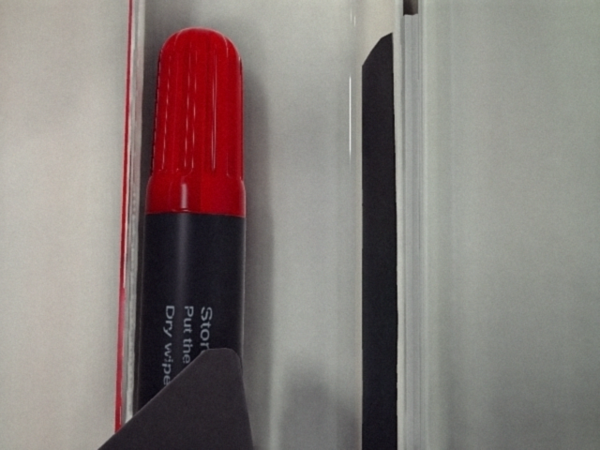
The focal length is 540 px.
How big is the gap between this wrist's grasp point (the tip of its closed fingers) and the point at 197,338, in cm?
1.2

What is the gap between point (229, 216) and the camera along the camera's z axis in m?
0.093

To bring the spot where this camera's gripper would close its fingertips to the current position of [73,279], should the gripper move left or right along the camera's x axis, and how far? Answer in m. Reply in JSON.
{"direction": "left", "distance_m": 0.031}

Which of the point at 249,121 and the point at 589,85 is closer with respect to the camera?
the point at 589,85

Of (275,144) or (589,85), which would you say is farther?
(275,144)

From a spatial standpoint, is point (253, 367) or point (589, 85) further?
point (253, 367)

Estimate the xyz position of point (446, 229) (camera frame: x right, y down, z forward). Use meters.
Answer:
(0.027, 0.001, 0.102)

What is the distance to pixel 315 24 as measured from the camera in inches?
4.61

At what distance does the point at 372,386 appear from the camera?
107mm

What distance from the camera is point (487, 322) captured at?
9.7cm

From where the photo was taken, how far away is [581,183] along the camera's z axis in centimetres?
8.6

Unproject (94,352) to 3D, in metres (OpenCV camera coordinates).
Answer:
(-0.039, 0.024, 0.103)

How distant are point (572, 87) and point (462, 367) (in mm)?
52

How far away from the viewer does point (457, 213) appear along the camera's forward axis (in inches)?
4.01

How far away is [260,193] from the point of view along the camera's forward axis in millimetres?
112

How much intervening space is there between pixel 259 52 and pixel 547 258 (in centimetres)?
6.9

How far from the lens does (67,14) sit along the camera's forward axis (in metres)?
0.105

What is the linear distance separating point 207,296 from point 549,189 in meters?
0.059

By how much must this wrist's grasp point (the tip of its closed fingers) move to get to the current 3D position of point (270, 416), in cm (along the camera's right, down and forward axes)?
(0.5, 1.5, 3.0)

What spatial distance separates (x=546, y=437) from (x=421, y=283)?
0.031m

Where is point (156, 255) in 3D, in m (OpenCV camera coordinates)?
(-0.024, 0.005, 0.091)

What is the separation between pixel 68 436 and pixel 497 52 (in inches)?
4.13

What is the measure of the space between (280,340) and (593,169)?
0.065 metres

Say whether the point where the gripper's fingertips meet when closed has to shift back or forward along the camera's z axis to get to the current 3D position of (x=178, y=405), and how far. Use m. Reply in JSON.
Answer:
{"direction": "back", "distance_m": 0.023}

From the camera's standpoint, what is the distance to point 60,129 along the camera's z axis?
0.340ft
